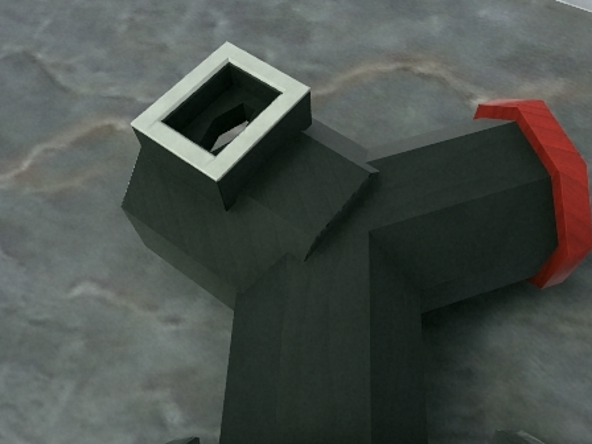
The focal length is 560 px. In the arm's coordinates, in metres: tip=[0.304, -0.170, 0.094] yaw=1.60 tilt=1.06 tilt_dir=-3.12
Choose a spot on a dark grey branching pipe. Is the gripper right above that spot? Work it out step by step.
Dark grey branching pipe: pixel (342, 230)
Going straight down, the gripper lands at: (348, 439)
Offset right in the image ~ -0.001 m
Offset up in the image ~ 0.036 m
Image right, in the arm's axes = (cos(yaw), sin(yaw)) = (cos(1.60), sin(1.60)) = (-0.029, 1.000)
Image up, in the arm's axes = (-sin(yaw), cos(yaw)) = (-1.000, -0.029)
Move = offset right * image right + offset up * image up = -0.001 * (-0.029, 1.000) + 0.036 * (-1.000, -0.029) = (-0.036, -0.002) m
New position = tip + move = (0.304, -0.170) + (-0.036, -0.002) = (0.268, -0.172) m
Length of the move = sqrt((-0.036)**2 + (-0.002)**2) = 0.036 m
Lined up (within 0.02 m)? 0.036 >= 0.02, so no
